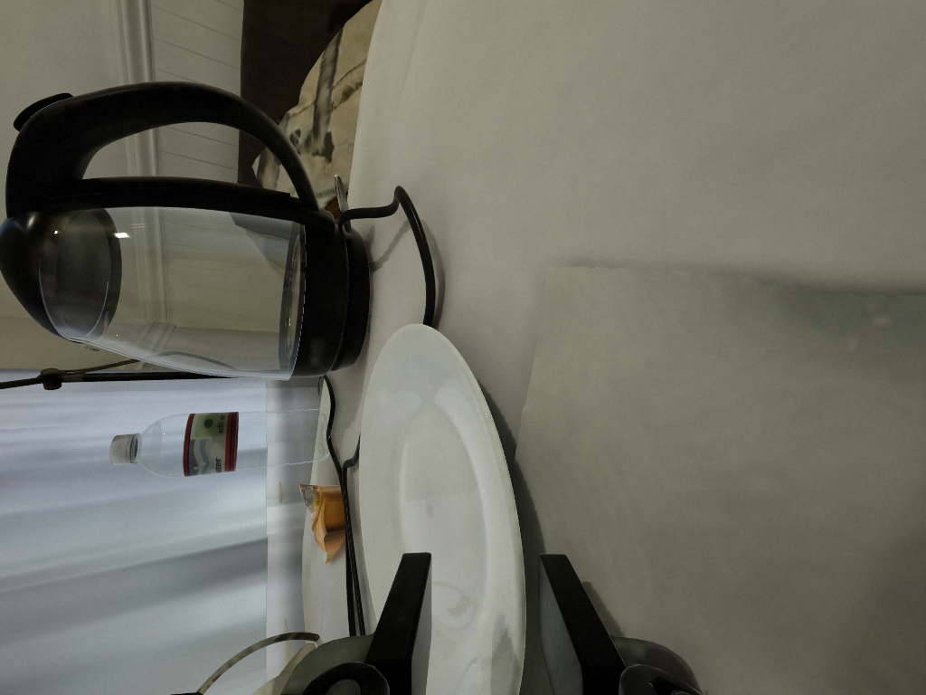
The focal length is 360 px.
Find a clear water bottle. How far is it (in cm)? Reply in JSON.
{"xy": [169, 437], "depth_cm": 34.7}
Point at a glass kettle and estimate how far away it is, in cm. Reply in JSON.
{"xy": [182, 279], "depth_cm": 22.7}
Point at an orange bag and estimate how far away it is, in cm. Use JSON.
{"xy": [330, 502], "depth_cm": 33.3}
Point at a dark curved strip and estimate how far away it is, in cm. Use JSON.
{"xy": [307, 637], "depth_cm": 28.0}
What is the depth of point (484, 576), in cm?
13.5
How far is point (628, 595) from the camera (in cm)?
8.7
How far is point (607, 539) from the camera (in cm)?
9.3
